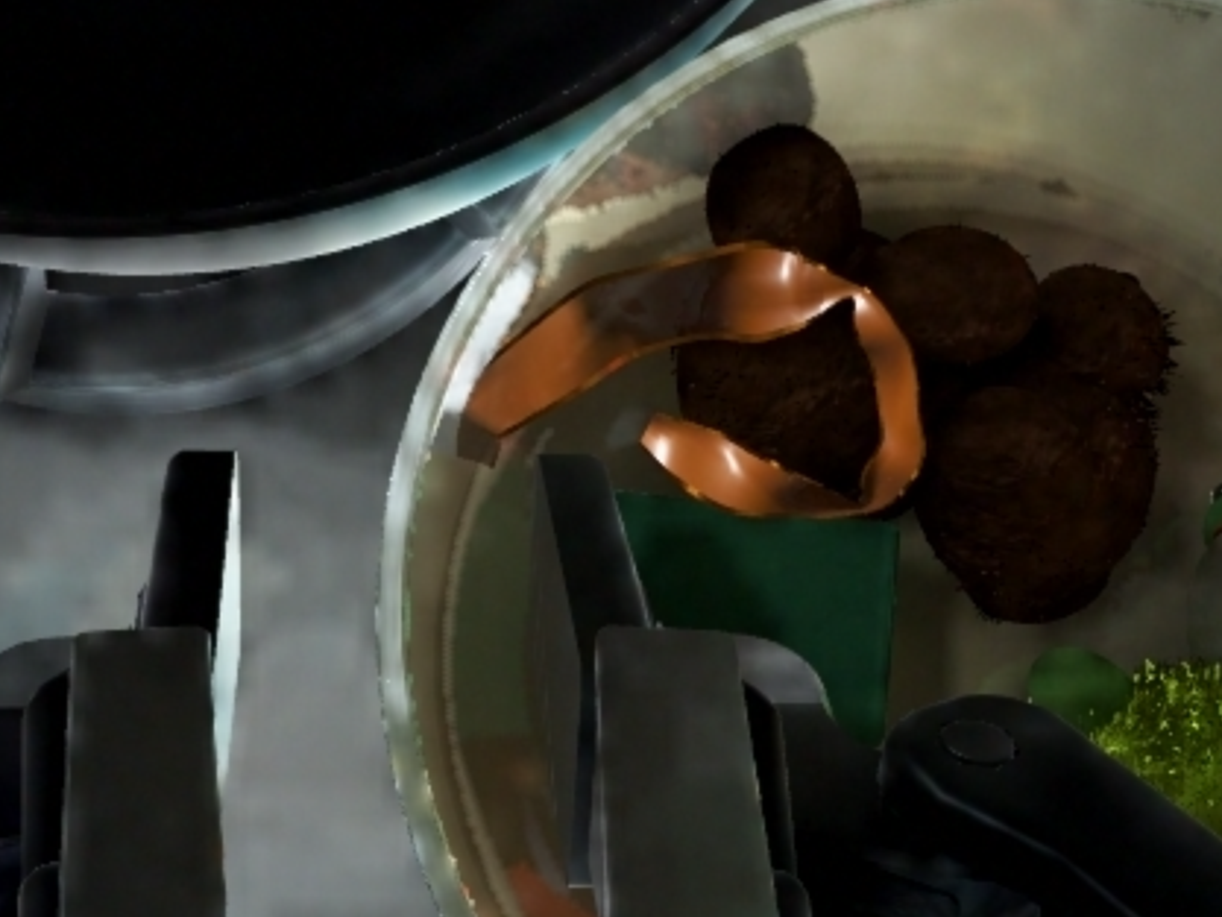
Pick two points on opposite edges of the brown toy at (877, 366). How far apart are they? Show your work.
Physical size ≈ 6.1 cm
Edges: (592, 278), (1160, 454)
Size in pixels = sqrt((1160 - 592)^2 + (454 - 278)^2) = 595 px
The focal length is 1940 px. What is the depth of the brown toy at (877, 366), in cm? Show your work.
Distance = focal length * physical size / size in pixels = 1940 * 6.1 / 595 = 19.9 cm
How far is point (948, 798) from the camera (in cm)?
12.8
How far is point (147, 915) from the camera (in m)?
0.11
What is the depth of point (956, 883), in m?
0.13
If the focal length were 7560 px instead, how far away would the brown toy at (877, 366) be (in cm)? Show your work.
Distance = focal length * physical size / size in pixels = 7560 * 6.1 / 595 = 77.5 cm
